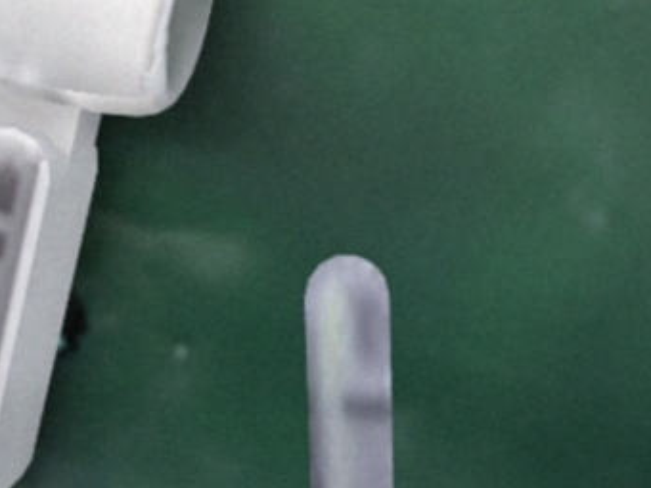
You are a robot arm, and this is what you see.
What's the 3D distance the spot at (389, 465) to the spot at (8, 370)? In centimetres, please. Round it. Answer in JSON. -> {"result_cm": 12}
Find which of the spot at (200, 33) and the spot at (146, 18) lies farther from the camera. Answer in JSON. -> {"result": "spot at (200, 33)"}
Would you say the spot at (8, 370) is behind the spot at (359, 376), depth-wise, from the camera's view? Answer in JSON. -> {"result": true}
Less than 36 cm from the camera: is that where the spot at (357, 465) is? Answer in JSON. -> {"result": true}
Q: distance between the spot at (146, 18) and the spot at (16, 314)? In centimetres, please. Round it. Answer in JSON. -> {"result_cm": 8}
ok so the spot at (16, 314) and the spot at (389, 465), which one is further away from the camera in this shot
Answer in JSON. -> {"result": "spot at (16, 314)"}
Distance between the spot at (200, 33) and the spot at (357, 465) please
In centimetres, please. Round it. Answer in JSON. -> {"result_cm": 14}
